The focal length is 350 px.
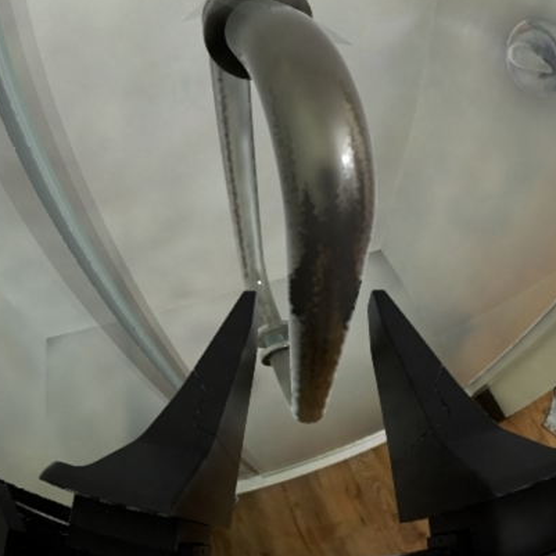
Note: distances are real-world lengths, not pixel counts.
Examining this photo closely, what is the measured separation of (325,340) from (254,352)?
23 millimetres

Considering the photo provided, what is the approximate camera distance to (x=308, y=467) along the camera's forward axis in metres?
0.987

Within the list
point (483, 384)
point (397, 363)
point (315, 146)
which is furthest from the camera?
point (483, 384)

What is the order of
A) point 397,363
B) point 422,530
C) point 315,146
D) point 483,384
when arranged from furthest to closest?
point 483,384, point 422,530, point 397,363, point 315,146

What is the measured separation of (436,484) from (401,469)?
0.075 ft

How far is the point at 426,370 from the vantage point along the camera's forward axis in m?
0.079

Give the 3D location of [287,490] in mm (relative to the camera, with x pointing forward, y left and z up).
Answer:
(953, -23, -668)

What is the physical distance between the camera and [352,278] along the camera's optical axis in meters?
0.073

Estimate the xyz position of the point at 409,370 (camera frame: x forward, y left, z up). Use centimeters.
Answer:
(8.0, -3.2, -2.4)

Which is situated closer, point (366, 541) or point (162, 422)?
point (162, 422)

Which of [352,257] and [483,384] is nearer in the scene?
[352,257]

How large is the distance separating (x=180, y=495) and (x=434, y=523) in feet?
0.213

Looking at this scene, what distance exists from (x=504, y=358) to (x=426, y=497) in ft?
3.494

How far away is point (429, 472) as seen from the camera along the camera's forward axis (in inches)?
2.62

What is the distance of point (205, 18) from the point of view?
0.069 m

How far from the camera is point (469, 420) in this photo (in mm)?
66

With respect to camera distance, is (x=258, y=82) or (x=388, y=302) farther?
(x=388, y=302)

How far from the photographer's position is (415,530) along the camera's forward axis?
2.744ft

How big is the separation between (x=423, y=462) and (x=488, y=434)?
0.68 inches

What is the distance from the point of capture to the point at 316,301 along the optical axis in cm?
7.9

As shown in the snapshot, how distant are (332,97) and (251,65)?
0.064ft

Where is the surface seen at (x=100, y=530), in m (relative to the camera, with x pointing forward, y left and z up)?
(0.051, 0.036, -0.052)

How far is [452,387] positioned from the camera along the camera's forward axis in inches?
2.91
